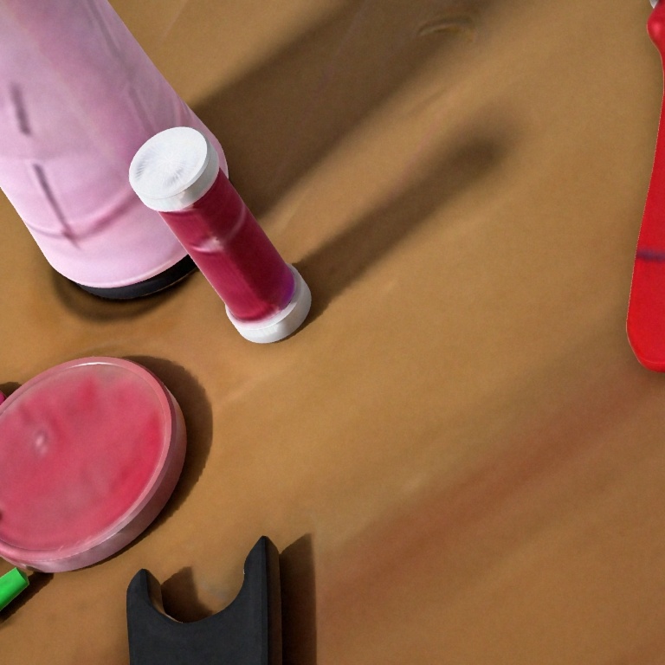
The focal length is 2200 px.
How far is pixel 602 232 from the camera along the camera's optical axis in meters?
0.502

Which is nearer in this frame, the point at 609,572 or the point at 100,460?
the point at 609,572

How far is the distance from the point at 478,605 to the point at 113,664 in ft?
0.279

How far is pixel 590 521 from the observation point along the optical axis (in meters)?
0.460

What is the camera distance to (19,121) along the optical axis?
1.622 ft

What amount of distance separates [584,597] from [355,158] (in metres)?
0.143

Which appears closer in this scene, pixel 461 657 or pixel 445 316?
pixel 461 657

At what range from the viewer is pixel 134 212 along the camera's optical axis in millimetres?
522

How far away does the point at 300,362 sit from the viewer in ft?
1.687

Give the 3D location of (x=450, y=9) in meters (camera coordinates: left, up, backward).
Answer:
(-0.030, 0.082, -0.560)

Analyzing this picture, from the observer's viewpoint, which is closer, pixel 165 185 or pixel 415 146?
pixel 165 185

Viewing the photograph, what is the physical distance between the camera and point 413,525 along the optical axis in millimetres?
477

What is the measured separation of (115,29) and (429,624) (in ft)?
0.507

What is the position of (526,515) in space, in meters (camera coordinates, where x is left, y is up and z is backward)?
(-0.041, -0.039, -0.467)

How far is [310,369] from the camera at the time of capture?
0.512 meters

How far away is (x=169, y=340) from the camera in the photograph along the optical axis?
1.751 feet
